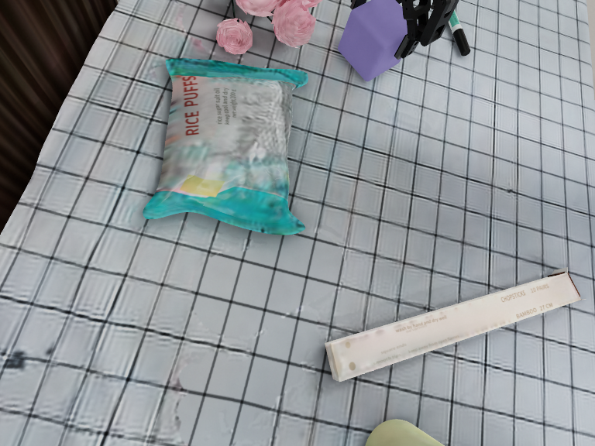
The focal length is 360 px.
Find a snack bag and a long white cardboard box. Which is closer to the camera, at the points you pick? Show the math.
Snack bag: pixel (218, 132), depth ≈ 41.5 cm
Long white cardboard box: pixel (344, 360), depth ≈ 37.6 cm
Comparison: 37.6 < 41.5
Closer to the camera: long white cardboard box
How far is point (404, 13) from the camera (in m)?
0.424
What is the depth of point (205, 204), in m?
0.407
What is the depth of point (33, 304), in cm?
36.5
